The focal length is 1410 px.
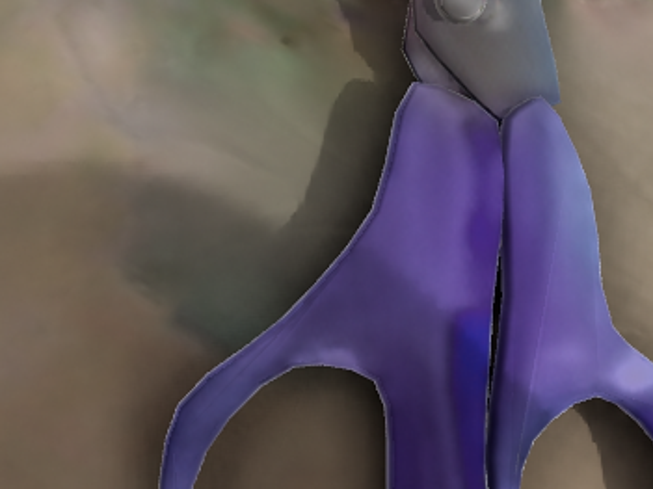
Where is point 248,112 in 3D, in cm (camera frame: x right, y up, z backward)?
(-0.8, 1.3, -13.9)

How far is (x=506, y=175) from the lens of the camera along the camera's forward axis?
0.435 feet

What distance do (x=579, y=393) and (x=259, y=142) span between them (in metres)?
0.039

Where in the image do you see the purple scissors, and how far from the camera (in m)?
(464, 43), 0.134 m

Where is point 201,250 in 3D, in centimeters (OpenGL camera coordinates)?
(-1.2, -0.1, -13.9)

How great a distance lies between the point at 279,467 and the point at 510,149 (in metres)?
0.038

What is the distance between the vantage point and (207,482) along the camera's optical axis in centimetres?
13.9

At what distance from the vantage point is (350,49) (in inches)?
5.48

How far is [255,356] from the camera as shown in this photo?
0.131 meters

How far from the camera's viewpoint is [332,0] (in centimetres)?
14.1

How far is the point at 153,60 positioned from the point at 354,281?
0.030 metres

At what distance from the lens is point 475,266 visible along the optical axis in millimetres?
132

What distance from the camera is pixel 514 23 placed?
0.134 m

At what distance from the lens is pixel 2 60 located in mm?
139
